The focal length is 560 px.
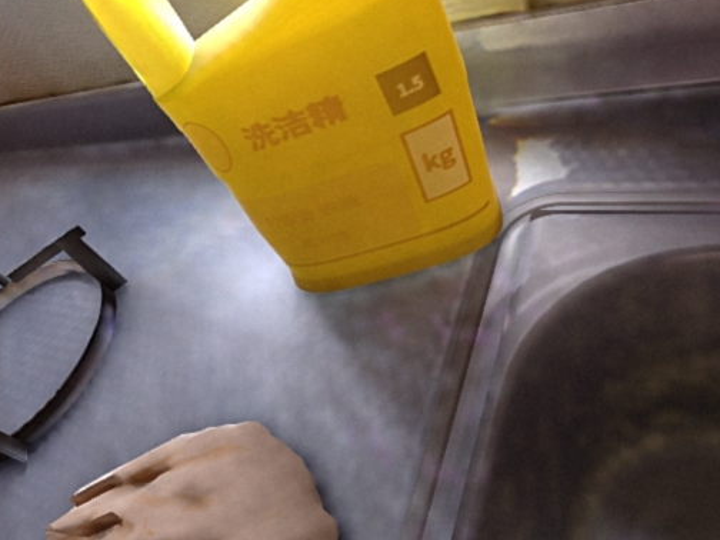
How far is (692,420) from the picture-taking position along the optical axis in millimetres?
411

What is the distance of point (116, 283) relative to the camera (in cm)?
44.5

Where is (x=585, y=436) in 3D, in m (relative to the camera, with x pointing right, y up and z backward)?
(0.153, -0.114, -0.393)

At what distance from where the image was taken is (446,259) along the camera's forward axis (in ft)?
1.105

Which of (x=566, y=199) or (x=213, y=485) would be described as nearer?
(x=213, y=485)

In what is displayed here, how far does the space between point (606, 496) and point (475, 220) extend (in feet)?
0.784

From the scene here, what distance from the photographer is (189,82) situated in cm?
25.5

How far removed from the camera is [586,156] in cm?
35.7

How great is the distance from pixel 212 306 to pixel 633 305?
27.2cm

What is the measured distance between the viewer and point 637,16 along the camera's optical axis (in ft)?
1.105

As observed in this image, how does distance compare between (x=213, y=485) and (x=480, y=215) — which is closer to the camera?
(x=213, y=485)

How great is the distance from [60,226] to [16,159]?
242mm

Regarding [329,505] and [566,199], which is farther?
[566,199]

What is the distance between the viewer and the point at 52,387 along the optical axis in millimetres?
407

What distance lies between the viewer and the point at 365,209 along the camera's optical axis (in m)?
0.306

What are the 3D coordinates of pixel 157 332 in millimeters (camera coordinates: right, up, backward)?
(-150, -45, -402)

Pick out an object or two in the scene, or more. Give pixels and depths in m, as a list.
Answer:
- yellow dish soap jug (317,126): 0.265 m
- pan support (32,429): 0.374 m

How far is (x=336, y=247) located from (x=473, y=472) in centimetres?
14.2
